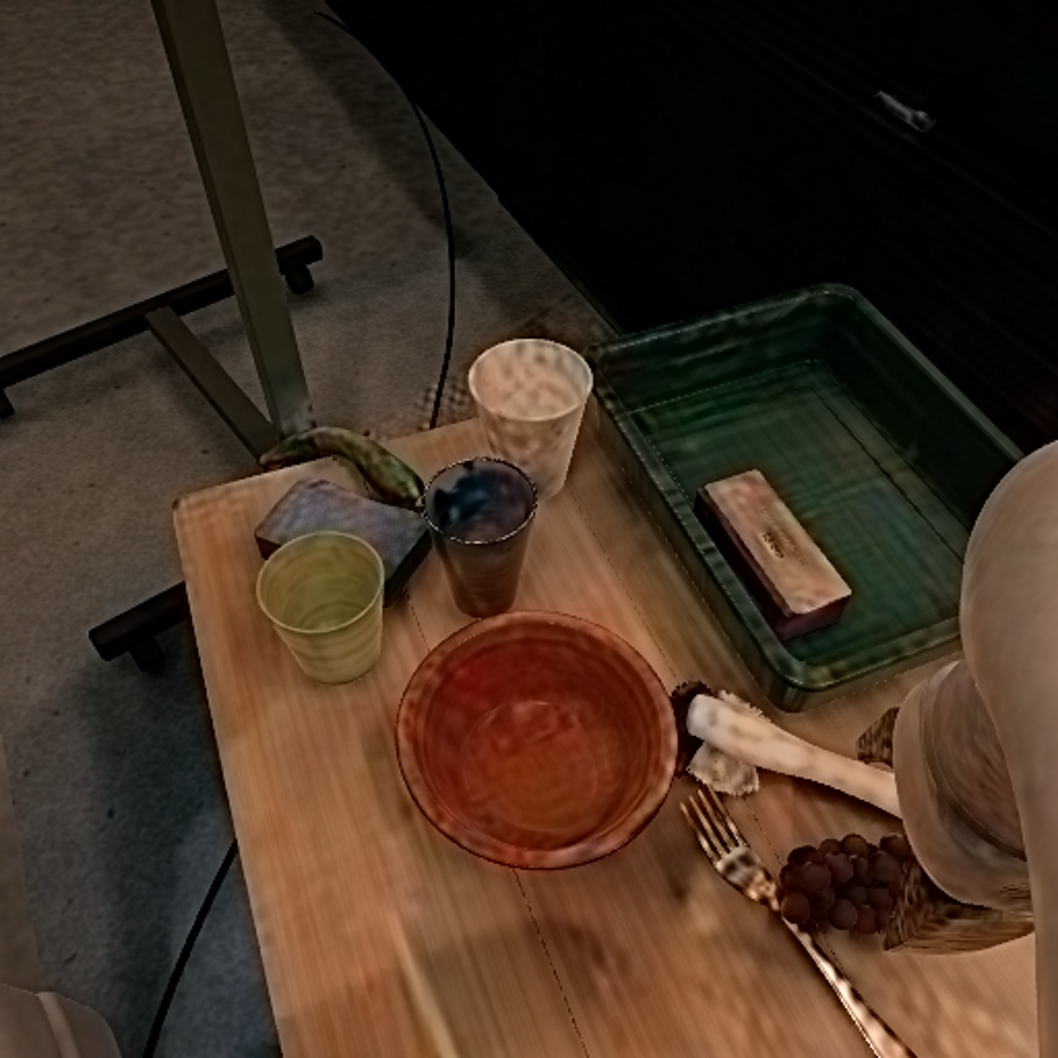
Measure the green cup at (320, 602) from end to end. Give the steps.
Actual size ≈ 10.0 cm
Opposite edges: (320, 533), (320, 681)
Size in pixels = 681 − 533 = 148 px
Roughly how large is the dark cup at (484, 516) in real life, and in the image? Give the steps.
Actual size ≈ 11.2 cm
Opposite edges: (464, 458), (514, 602)
Size in pixels = √((514 − 464)² + (602 − 458)²) = 152 px
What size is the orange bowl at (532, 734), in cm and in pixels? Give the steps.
Actual size ≈ 16.2 cm
Opposite edges: (396, 739), (677, 739)
Size in pixels = 677 − 396 = 281 px
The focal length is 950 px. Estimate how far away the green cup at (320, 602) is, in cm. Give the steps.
Depth = focal length × actual size / size in pixels = 950 × 10.0 / 148 = 64.2 cm
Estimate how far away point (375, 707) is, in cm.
63.9
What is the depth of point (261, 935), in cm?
54.5
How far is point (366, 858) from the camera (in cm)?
57.4
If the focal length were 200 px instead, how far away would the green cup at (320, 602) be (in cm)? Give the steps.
Depth = focal length × actual size / size in pixels = 200 × 10.0 / 148 = 13.5 cm
